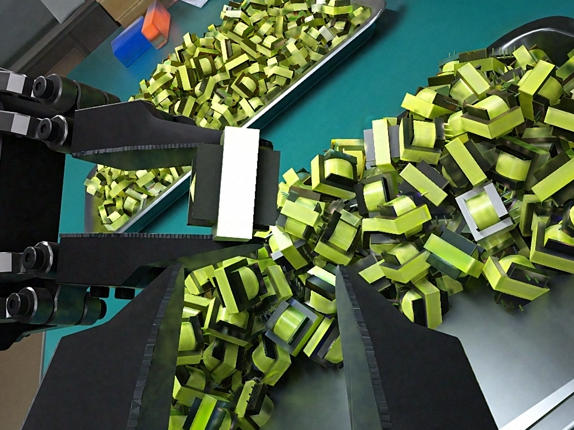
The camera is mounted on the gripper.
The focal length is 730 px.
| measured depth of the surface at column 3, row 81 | 20 cm |
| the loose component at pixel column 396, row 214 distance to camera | 35 cm |
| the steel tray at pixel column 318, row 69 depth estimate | 69 cm |
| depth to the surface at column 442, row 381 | 9 cm |
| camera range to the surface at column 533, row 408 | 28 cm |
